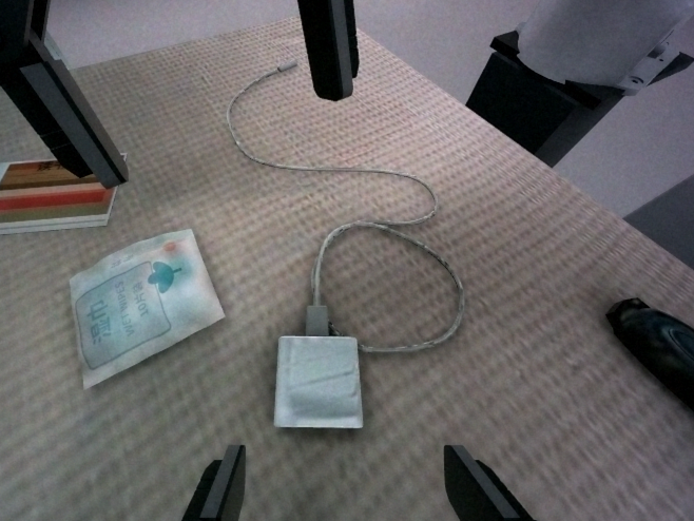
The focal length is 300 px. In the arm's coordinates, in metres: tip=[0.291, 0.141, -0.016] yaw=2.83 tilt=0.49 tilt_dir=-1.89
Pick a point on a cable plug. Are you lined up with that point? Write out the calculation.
Cable plug: pixel (317, 327)
Spot straight below the gripper: (332, 445)
Offset right in the picture ~ -0.009 m
Offset up in the picture ~ 0.067 m
Picture right, in the arm's axes = (cos(yaw), sin(yaw)) = (cos(2.83), sin(2.83)) = (-0.952, 0.307)
Picture up, in the arm's axes = (-sin(yaw), cos(yaw)) = (-0.307, -0.952)
Move = offset right * picture right + offset up * picture up = -0.009 * (-0.952, 0.307) + 0.067 * (-0.307, -0.952) = (-0.012, -0.067) m
Goal = tip + move = (0.291, 0.141) + (-0.012, -0.067) = (0.279, 0.074) m
Distance to move = sqrt((-0.012)**2 + (-0.067)**2) = 0.068 m
Lined up (within 0.02 m)? 0.068 >= 0.02, so no
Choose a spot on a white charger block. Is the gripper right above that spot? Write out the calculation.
White charger block: pixel (302, 401)
Spot straight below the gripper: (332, 445)
Offset right in the picture ~ -0.020 m
Offset up in the picture ~ 0.023 m
Picture right, in the arm's axes = (cos(yaw), sin(yaw)) = (cos(2.83), sin(2.83)) = (-0.952, 0.307)
Picture up, in the arm's axes = (-sin(yaw), cos(yaw)) = (-0.307, -0.952)
Move = offset right * picture right + offset up * picture up = -0.020 * (-0.952, 0.307) + 0.023 * (-0.307, -0.952) = (0.012, -0.028) m
Goal = tip + move = (0.291, 0.141) + (0.012, -0.028) = (0.303, 0.113) m
Distance to move = sqrt(0.012**2 + (-0.028)**2) = 0.030 m
Lined up (within 0.02 m)? 0.030 >= 0.02, so no
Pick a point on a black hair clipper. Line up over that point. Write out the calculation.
Black hair clipper: pixel (657, 344)
Spot straight below the gripper: (332, 445)
Offset right in the picture ~ 0.214 m
Offset up in the picture ~ 0.056 m
Picture right, in the arm's axes = (cos(yaw), sin(yaw)) = (cos(2.83), sin(2.83)) = (-0.952, 0.307)
Picture up, in the arm's axes = (-sin(yaw), cos(yaw)) = (-0.307, -0.952)
Move = offset right * picture right + offset up * picture up = 0.214 * (-0.952, 0.307) + 0.056 * (-0.307, -0.952) = (-0.221, 0.012) m
Goal = tip + move = (0.291, 0.141) + (-0.221, 0.012) = (0.070, 0.153) m
Distance to move = sqrt((-0.221)**2 + 0.012**2) = 0.221 m
Lined up before moving (within 0.02 m)? 0.221 >= 0.02, so no
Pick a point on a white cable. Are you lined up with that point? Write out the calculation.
White cable: pixel (332, 235)
Spot straight below the gripper: (332, 445)
Offset right in the picture ~ 0.005 m
Offset up in the picture ~ 0.145 m
Picture right, in the arm's axes = (cos(yaw), sin(yaw)) = (cos(2.83), sin(2.83)) = (-0.952, 0.307)
Picture up, in the arm's axes = (-sin(yaw), cos(yaw)) = (-0.307, -0.952)
Move = offset right * picture right + offset up * picture up = 0.005 * (-0.952, 0.307) + 0.145 * (-0.307, -0.952) = (-0.049, -0.137) m
Goal = tip + move = (0.291, 0.141) + (-0.049, -0.137) = (0.242, 0.004) m
Distance to move = sqrt((-0.049)**2 + (-0.137)**2) = 0.145 m
Lined up (within 0.02 m)? 0.145 >= 0.02, so no
